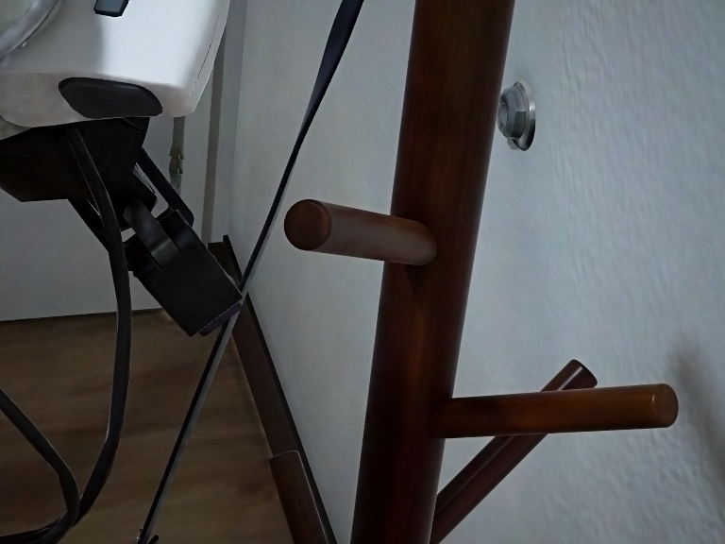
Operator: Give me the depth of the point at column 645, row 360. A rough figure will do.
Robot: around 1.2 metres
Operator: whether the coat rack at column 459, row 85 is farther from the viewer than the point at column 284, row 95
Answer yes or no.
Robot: no
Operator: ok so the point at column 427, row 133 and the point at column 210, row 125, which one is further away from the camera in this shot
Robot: the point at column 210, row 125
